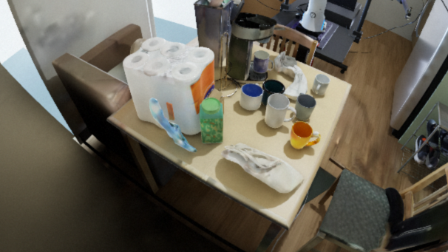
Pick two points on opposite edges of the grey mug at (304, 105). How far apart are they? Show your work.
Real span ≈ 11.6 cm
Edge pixels: (298, 118), (309, 95)
Span in the image = √((309 − 298)² + (118 − 95)²) = 25 px
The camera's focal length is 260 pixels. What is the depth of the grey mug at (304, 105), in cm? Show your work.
Depth = focal length × real span / span in the image = 260 × 11.6 / 25 = 120.6 cm
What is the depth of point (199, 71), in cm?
86.4
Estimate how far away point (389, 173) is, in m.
1.887
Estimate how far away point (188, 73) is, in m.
0.851
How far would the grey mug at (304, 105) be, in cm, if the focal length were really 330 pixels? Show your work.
Depth = focal length × real span / span in the image = 330 × 11.6 / 25 = 153.1 cm
